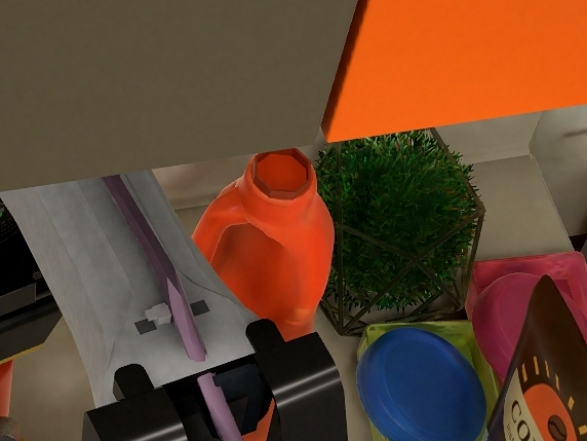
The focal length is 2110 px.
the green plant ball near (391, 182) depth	126cm
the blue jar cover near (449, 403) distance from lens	127cm
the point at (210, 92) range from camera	55cm
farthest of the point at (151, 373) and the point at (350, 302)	The point at (350, 302)
